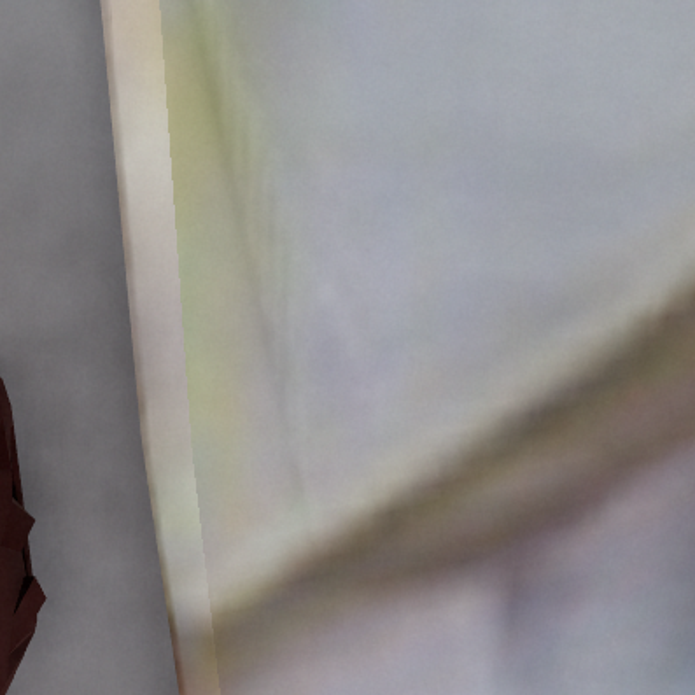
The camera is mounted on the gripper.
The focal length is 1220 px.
The point at 571,233 has a depth from the camera of 48 millimeters.
The distance from the point at 571,233 to the point at 104,660 is 65 millimeters.
The extra depth of the point at 104,660 over the point at 268,151 is 59 millimeters.
